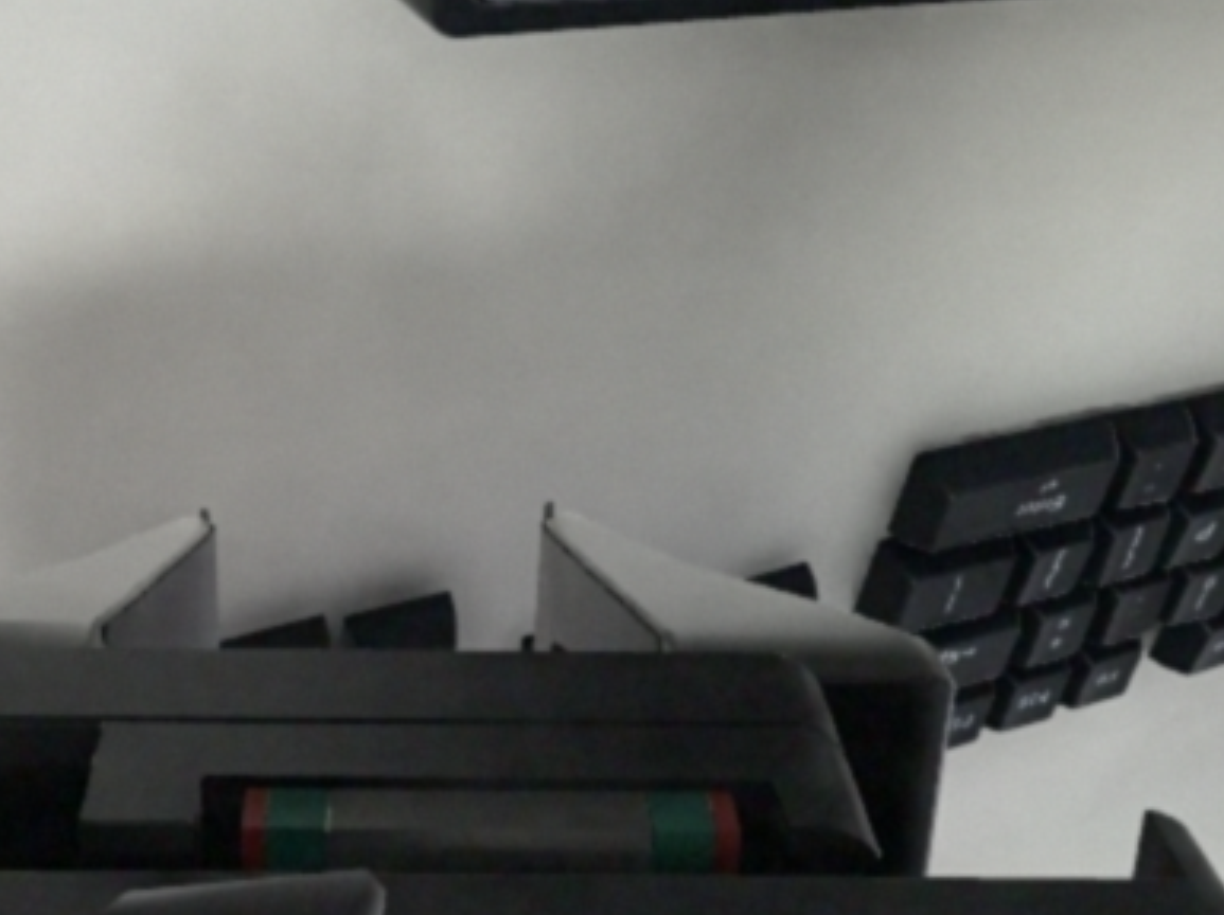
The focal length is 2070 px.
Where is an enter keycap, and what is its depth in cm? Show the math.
Position in the image: (980, 506)
Opposite edges: (893, 509), (1118, 459)
Apparent size = sqrt((1118 - 893)^2 + (509 - 459)^2) = 230 px
True size: about 4.1 cm
Distance from the camera = focal length * true size / apparent size = 2070 * 4.1 / 230 = 36.9 cm
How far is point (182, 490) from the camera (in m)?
0.29
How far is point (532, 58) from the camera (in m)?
0.27
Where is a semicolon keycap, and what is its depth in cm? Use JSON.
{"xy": [1219, 427], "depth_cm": 36.7}
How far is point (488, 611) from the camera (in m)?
0.33
